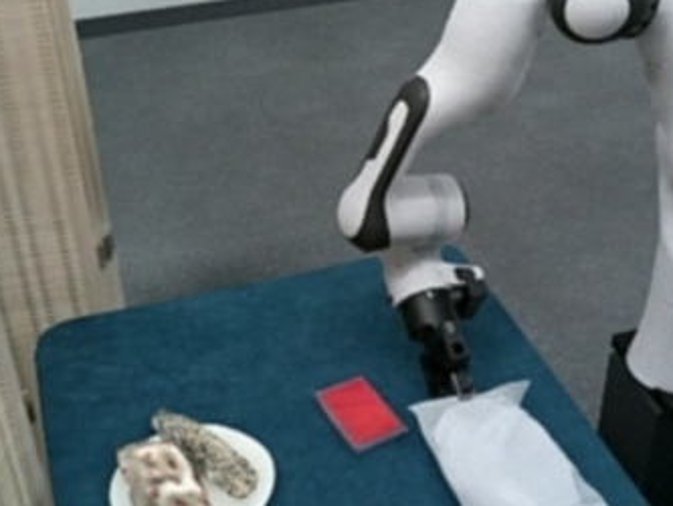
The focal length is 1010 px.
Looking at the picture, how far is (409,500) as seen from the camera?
4.237 feet

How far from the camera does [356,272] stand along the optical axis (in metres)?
1.707

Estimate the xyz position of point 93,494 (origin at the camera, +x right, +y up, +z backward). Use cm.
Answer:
(-31.3, -31.2, -131.8)

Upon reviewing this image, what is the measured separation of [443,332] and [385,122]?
0.940 feet

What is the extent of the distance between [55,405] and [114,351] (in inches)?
5.24

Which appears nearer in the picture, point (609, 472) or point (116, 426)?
point (609, 472)

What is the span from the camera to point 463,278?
1.400 metres

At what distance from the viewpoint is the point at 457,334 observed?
4.332ft

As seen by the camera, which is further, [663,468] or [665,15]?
[663,468]

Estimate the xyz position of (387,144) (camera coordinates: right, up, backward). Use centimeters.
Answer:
(6.3, 13.5, -125.5)

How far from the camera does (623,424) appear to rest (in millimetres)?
1517

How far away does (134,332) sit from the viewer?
5.215 feet

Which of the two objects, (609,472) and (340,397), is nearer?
(609,472)

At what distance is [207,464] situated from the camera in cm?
130.9

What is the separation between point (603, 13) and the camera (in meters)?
1.051

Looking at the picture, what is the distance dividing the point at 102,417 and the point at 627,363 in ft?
2.505

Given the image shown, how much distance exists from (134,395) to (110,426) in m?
0.065
